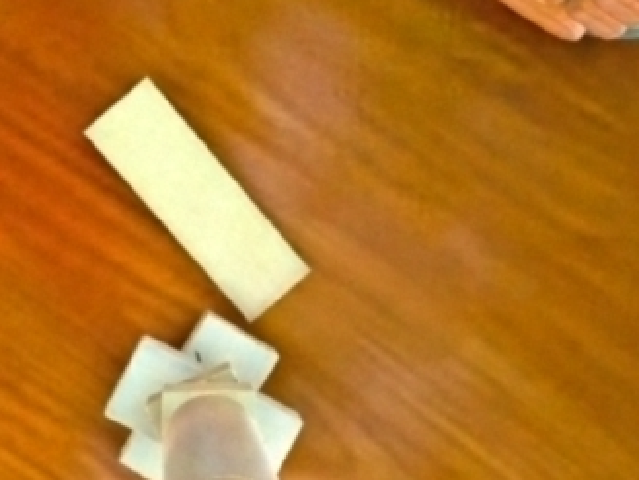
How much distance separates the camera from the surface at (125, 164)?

0.368 m, roughly.

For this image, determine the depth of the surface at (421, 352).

Estimated at 0.401 m.

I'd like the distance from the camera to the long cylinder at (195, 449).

Its depth is about 0.270 m.

